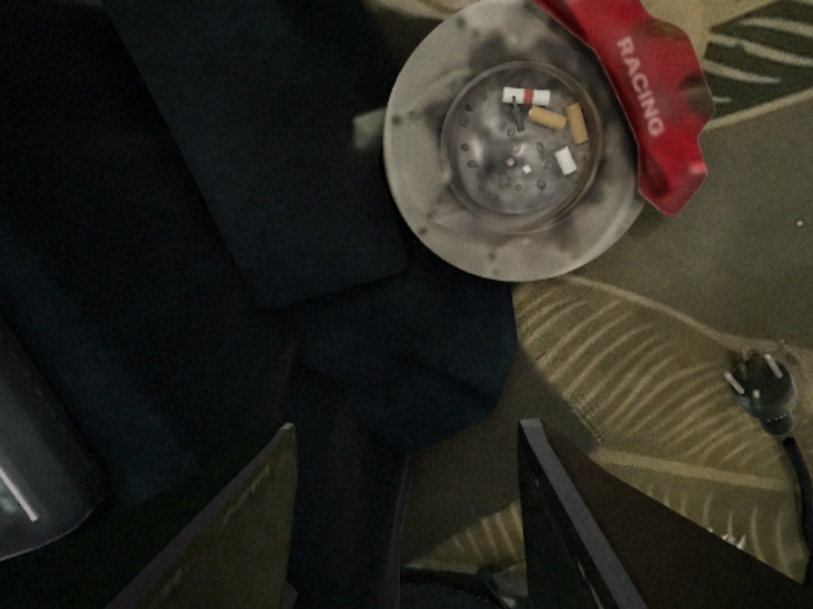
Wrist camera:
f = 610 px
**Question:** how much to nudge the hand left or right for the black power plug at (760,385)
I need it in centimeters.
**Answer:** Right by 19.9 cm

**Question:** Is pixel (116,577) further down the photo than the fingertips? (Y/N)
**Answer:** Y

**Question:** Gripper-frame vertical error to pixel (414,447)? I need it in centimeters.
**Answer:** Down by 9.3 cm

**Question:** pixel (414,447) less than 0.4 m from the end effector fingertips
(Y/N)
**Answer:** Y

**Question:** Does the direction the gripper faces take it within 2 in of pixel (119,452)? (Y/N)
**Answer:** N

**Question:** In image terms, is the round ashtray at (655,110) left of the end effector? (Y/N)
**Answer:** N

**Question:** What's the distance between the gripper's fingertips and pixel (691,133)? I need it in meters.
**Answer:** 0.249 m

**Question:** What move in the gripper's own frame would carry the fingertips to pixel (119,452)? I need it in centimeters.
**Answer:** Left by 10.2 cm, down by 2.4 cm, forward by 8.1 cm

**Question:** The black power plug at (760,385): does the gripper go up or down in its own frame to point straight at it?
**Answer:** Down

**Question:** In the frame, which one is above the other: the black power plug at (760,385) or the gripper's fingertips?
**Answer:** The black power plug at (760,385)

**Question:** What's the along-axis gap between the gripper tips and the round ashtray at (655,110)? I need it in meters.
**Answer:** 0.181 m

